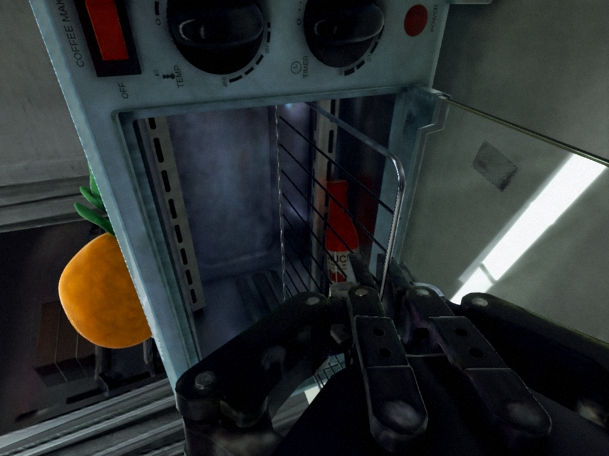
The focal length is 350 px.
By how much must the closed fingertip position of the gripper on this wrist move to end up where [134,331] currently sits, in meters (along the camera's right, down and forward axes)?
(-0.167, 0.059, 0.101)

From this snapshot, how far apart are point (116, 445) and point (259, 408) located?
1.958 metres

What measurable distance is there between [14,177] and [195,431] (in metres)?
1.190

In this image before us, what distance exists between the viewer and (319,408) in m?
0.081

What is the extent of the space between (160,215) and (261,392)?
13.2 centimetres

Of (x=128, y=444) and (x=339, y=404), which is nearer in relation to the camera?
(x=339, y=404)

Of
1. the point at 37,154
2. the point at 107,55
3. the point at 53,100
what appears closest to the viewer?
the point at 107,55

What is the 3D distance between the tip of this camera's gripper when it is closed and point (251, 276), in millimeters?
260

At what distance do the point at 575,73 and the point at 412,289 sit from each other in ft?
0.399

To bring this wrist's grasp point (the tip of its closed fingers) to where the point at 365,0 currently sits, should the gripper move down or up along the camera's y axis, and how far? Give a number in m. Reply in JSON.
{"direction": "up", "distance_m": 0.120}

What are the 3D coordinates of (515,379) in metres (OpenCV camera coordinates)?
(0.049, 0.035, 0.080)

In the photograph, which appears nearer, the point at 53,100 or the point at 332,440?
the point at 332,440

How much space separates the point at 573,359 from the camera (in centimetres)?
9.6

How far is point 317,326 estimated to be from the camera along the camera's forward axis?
4.64 inches

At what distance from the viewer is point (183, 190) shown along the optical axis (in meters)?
0.331

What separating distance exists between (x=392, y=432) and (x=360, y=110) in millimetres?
230

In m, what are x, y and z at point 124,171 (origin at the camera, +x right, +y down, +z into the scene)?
(-0.078, -0.024, 0.149)

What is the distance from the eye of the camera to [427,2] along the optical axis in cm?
16.3

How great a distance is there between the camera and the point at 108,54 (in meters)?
0.123

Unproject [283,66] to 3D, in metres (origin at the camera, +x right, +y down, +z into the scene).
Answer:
(-0.009, -0.071, 0.152)

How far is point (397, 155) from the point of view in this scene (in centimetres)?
21.3

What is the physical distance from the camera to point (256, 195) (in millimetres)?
367

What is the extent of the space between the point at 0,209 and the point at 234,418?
129.4 centimetres

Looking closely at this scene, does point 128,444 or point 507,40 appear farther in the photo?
point 128,444

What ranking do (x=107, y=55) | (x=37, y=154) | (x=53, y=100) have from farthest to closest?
1. (x=37, y=154)
2. (x=53, y=100)
3. (x=107, y=55)

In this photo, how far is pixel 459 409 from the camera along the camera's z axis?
80mm

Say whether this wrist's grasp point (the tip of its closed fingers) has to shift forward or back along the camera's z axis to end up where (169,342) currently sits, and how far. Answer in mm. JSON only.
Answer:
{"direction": "forward", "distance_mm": 41}
